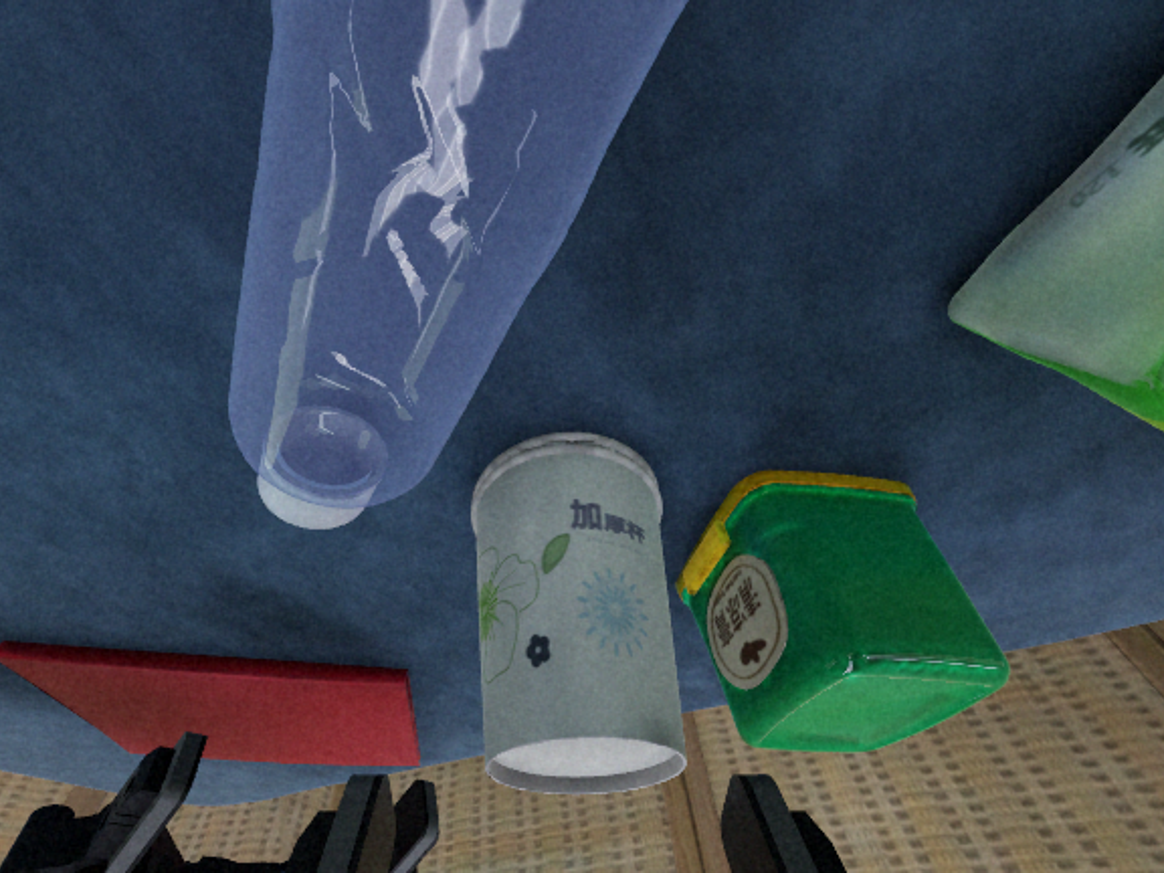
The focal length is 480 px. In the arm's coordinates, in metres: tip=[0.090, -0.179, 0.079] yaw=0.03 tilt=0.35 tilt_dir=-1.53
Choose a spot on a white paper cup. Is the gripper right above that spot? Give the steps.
White paper cup: at (619, 716)
Where the gripper would land: (555, 722)
Error right in the image ≈ 0.015 m
Error up in the image ≈ 0.001 m
Image right, in the arm's axes = (cos(yaw), sin(yaw)) = (cos(0.03), sin(0.03)) = (1.000, 0.030)
Image up, in the arm's axes = (-sin(yaw), cos(yaw)) = (-0.030, 1.000)
Move = error right × image right + error up × image up = 0.015 × (1.000, 0.030) + 0.001 × (-0.030, 1.000) = (0.015, 0.001) m
Goal = tip + move = (0.090, -0.179) + (0.015, 0.001) = (0.105, -0.178) m
Distance to move = √(0.015² + 0.001²) = 0.015 m
Lined up (within 0.02 m)? 0.015 < 0.02, so yes
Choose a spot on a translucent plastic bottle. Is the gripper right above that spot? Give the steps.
Translucent plastic bottle: at (366, 330)
Where the gripper would land: (555, 722)
Error right in the image ≈ -0.034 m
Error up in the image ≈ 0.082 m
Image right, in the arm's axes = (cos(yaw), sin(yaw)) = (cos(0.03), sin(0.03)) = (1.000, 0.030)
Image up, in the arm's axes = (-sin(yaw), cos(yaw)) = (-0.030, 1.000)
Move = error right × image right + error up × image up = -0.034 × (1.000, 0.030) + 0.082 × (-0.030, 1.000) = (-0.036, 0.081) m
Goal = tip + move = (0.090, -0.179) + (-0.036, 0.081) = (0.054, -0.098) m
Distance to move = √((-0.036)² + 0.081²) = 0.089 m
Lined up (within 0.02 m)? 0.089 ≥ 0.02, so no
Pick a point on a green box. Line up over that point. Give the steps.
Green box: at (886, 645)
Where the gripper would land: (555, 722)
Error right in the image ≈ 0.095 m
Error up in the image ≈ -0.012 m (measured parallel to the ground, though from here the point appears above the landing spot)
Image right, in the arm's axes = (cos(yaw), sin(yaw)) = (cos(0.03), sin(0.03)) = (1.000, 0.030)
Image up, in the arm's axes = (-sin(yaw), cos(yaw)) = (-0.030, 1.000)
Move = error right × image right + error up × image up = 0.095 × (1.000, 0.030) + (-0.012) × (-0.030, 1.000) = (0.095, -0.009) m
Goal = tip + move = (0.090, -0.179) + (0.095, -0.009) = (0.185, -0.188) m
Distance to move = √(0.095² + (-0.009)²) = 0.095 m
Already lined up (within 0.02 m)? 0.095 ≥ 0.02, so no
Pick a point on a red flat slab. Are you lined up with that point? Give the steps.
Red flat slab: at (289, 716)
Where the gripper would land: (555, 722)
Error right in the image ≈ -0.172 m
Error up in the image ≈ -0.244 m
Image right, in the arm's axes = (cos(yaw), sin(yaw)) = (cos(0.03), sin(0.03)) = (1.000, 0.030)
Image up, in the arm's axes = (-sin(yaw), cos(yaw)) = (-0.030, 1.000)
Move = error right × image right + error up × image up = -0.172 × (1.000, 0.030) + (-0.244) × (-0.030, 1.000) = (-0.165, -0.249) m
Goal = tip + move = (0.090, -0.179) + (-0.165, -0.249) = (-0.075, -0.428) m
Distance to move = √((-0.165)² + (-0.249)²) = 0.299 m
Lined up (within 0.02 m)? 0.299 ≥ 0.02, so no
